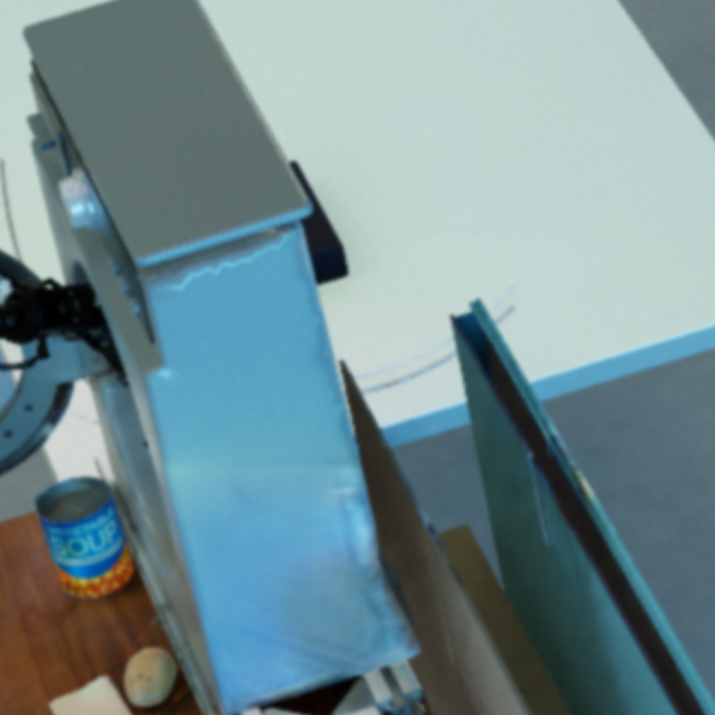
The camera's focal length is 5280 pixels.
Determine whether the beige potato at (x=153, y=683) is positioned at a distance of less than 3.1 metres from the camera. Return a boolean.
false
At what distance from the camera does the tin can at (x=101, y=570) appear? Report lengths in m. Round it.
4.4 metres
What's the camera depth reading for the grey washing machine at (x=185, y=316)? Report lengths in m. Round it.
4.0 metres
